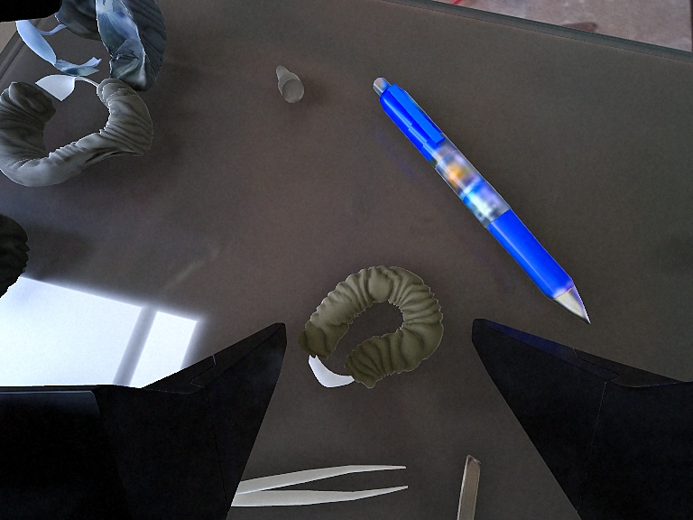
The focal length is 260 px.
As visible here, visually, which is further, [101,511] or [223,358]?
[223,358]

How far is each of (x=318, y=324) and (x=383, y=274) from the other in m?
0.034

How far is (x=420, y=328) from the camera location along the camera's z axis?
102 mm

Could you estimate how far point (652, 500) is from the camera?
0.160ft

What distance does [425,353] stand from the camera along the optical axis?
0.100 meters

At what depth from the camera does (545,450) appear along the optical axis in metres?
0.072

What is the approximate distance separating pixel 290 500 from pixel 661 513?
105mm

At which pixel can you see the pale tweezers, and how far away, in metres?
(255,497), 0.100 metres

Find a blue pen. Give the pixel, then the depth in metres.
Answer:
(496, 222), 0.117 metres

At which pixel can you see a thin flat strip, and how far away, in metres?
(474, 469), 0.104 metres

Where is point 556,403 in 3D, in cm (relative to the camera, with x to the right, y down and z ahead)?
(5.5, 3.8, 6.8)

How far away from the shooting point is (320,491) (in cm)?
10.3

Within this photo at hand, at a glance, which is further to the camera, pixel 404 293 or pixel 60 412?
pixel 404 293

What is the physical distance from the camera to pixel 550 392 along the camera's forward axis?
0.069 m

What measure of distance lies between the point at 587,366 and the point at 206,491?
9.4cm

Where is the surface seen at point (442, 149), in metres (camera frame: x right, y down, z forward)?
(0.046, -0.053, 0.124)

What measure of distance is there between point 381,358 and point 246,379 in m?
0.050

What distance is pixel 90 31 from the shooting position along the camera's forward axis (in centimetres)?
14.3

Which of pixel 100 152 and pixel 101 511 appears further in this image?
pixel 100 152

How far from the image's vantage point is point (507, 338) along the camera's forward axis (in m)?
0.085
